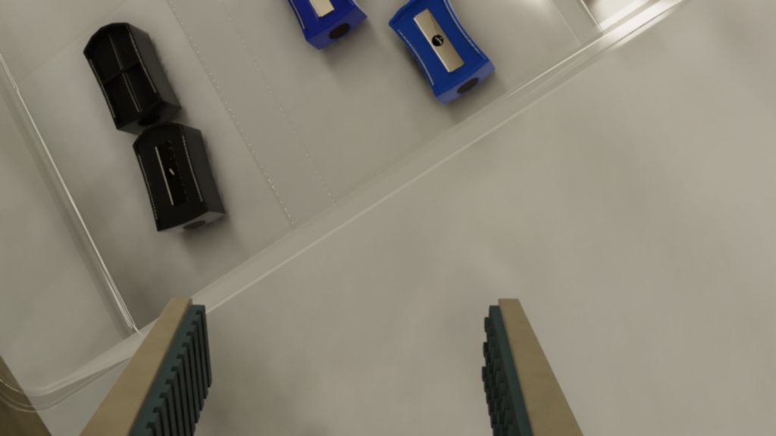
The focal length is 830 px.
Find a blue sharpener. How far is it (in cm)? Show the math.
Position in the image: (442, 70)
Edge pixels: (416, 60), (463, 29)
Size in the image = √((463 − 416)² + (60 − 29)²) = 56 px
Actual size ≈ 1.7 cm
Distance = focal length × actual size ÷ size in the image = 830 × 1.7 ÷ 56 = 25.2 cm
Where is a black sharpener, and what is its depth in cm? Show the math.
Position in the image: (131, 76)
Edge pixels: (100, 89), (159, 62)
Size in the image = √((159 − 100)² + (89 − 62)²) = 65 px
Actual size ≈ 2.2 cm
Distance = focal length × actual size ÷ size in the image = 830 × 2.2 ÷ 65 = 28.1 cm
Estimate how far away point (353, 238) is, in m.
0.276
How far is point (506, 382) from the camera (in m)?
0.148
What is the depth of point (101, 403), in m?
0.139
